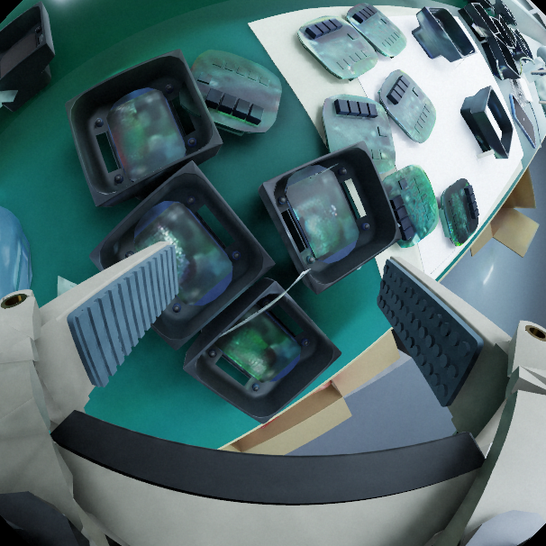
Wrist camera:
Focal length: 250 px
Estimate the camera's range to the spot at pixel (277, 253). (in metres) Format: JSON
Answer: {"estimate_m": 0.222}
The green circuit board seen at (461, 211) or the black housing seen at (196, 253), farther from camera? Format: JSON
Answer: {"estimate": "green circuit board"}
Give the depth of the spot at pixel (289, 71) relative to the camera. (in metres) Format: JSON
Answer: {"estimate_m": 0.191}
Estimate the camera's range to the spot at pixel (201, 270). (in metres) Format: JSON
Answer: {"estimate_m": 0.184}
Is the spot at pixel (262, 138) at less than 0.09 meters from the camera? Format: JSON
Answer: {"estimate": false}
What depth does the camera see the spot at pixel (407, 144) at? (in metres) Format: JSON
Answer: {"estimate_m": 0.238}
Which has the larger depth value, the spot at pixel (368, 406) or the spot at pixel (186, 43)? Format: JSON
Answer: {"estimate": "spot at pixel (368, 406)"}
